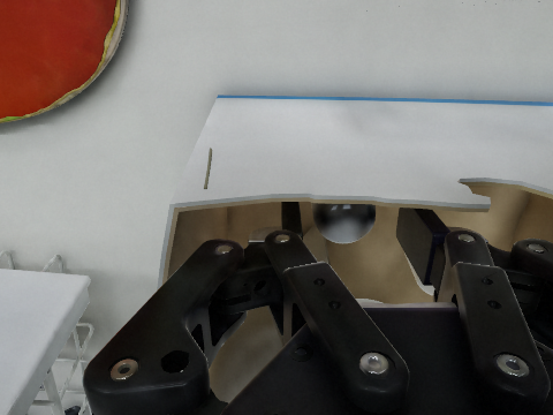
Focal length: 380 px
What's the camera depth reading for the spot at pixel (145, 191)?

I'd estimate 251 mm.

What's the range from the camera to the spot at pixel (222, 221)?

Depth: 247 mm.

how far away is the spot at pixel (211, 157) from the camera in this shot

Depth: 144 mm.

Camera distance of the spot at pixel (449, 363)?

80 mm.

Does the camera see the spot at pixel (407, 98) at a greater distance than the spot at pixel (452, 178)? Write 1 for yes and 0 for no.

1

